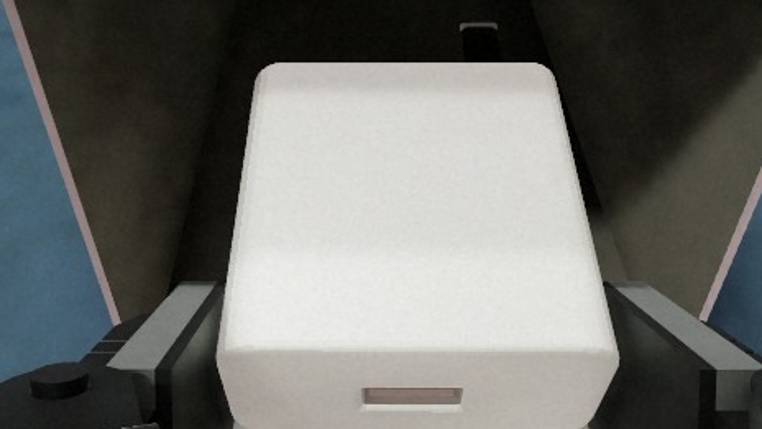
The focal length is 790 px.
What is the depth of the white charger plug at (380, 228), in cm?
10.7
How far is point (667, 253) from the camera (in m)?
0.150
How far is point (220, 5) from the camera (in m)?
0.238
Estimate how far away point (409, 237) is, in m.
0.106
